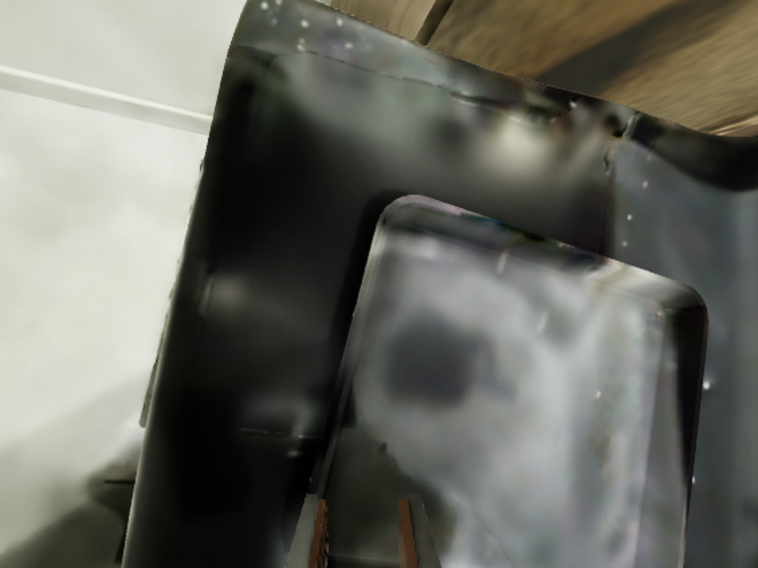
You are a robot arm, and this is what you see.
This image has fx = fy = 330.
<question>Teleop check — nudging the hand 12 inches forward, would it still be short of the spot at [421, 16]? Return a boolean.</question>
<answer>false</answer>
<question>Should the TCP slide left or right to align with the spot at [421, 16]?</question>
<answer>It's right for the spot at [421, 16].</answer>
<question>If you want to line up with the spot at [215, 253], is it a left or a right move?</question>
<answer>Hmm, left.</answer>
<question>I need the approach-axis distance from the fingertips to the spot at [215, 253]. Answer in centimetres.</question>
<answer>About 6.4 centimetres along the axis.</answer>
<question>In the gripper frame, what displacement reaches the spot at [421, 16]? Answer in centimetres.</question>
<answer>Move the gripper 4.6 centimetres to the right, 25.8 centimetres up and 18.3 centimetres forward.</answer>
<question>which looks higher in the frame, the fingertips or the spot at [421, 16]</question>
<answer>In the frame, the spot at [421, 16] appears higher than the fingertips.</answer>
